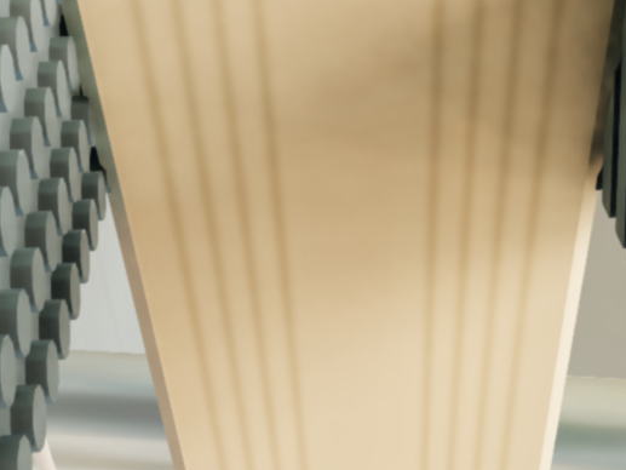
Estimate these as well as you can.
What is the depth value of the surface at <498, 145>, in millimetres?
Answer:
90 millimetres
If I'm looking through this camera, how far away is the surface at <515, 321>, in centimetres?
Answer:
10.5 centimetres
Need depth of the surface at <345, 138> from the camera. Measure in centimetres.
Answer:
8.9 centimetres
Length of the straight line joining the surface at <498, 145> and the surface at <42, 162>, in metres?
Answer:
0.031 metres
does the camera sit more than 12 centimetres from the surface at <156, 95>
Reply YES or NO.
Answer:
NO
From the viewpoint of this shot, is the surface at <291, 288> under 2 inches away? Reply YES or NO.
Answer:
NO
